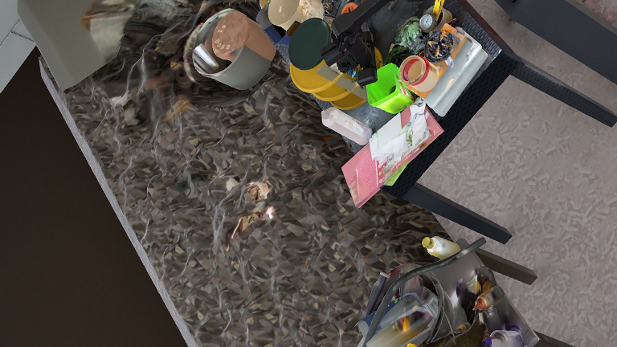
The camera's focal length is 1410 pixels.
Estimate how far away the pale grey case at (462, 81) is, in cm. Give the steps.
Physical size ≈ 24.5 cm
Opposite edges: (437, 113), (486, 53)
Size in the image = √((486 − 437)² + (113 − 53)²) = 77 px
Distance from the camera = focal length × physical size / size in the image = 1410 × 24.5 / 77 = 448.6 cm
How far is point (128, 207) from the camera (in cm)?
620.1
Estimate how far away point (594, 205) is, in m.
4.85
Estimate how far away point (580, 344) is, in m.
4.74
